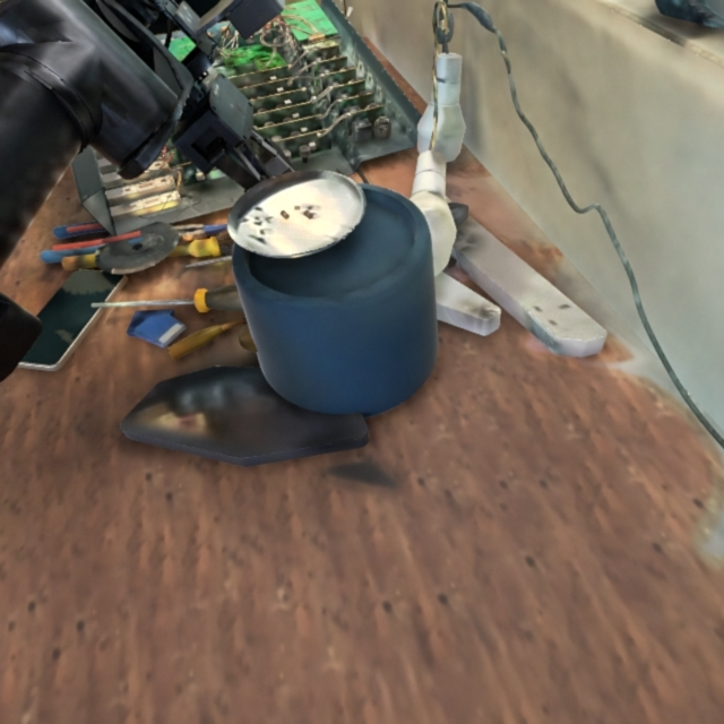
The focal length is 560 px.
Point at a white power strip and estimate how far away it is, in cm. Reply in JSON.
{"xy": [556, 316], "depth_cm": 53.4}
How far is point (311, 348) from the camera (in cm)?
44.1
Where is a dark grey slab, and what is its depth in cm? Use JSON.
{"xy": [227, 424], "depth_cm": 50.3}
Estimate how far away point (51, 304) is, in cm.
65.0
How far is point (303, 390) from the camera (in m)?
0.485
